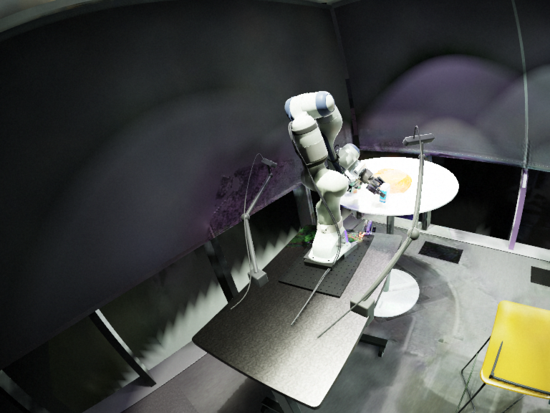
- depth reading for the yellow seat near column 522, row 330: 2.4 feet.
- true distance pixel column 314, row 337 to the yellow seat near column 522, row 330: 3.1 feet.
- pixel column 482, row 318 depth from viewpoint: 5.0 feet.
